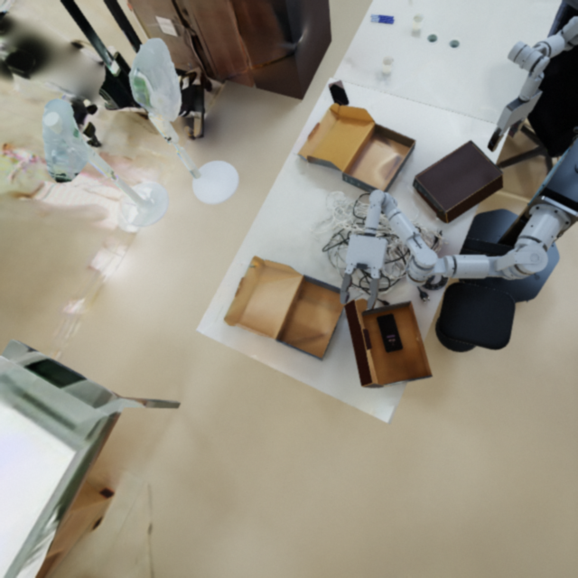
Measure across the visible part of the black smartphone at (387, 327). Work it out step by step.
Physical size ≈ 17.0 cm
Edges: (384, 315), (394, 351)
Size in the image = √((394 − 384)² + (351 − 315)²) = 37 px
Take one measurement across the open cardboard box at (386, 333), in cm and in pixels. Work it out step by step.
Physical size ≈ 35.0 cm
Edges: (381, 307), (397, 384)
Size in the image = √((397 − 381)² + (384 − 307)²) = 79 px
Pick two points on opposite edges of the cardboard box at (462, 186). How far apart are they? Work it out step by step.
Physical size ≈ 28.4 cm
Edges: (443, 157), (475, 205)
Size in the image = √((475 − 443)² + (205 − 157)²) = 58 px
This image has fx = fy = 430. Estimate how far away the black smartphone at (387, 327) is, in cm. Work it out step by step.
Depth = focal length × physical size / size in the image = 430 × 17.0 / 37 = 197.6 cm
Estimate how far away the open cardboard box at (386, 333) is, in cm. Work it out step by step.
Depth = focal length × physical size / size in the image = 430 × 35.0 / 79 = 190.5 cm
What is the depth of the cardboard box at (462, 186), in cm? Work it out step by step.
Depth = focal length × physical size / size in the image = 430 × 28.4 / 58 = 210.6 cm
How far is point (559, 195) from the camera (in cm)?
161.6
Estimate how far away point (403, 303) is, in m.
1.949
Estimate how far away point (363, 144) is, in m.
2.231
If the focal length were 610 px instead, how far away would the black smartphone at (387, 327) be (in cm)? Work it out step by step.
Depth = focal length × physical size / size in the image = 610 × 17.0 / 37 = 280.3 cm
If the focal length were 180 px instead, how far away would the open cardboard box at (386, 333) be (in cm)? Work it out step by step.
Depth = focal length × physical size / size in the image = 180 × 35.0 / 79 = 79.7 cm
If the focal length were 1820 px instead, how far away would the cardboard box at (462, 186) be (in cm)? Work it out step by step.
Depth = focal length × physical size / size in the image = 1820 × 28.4 / 58 = 891.2 cm
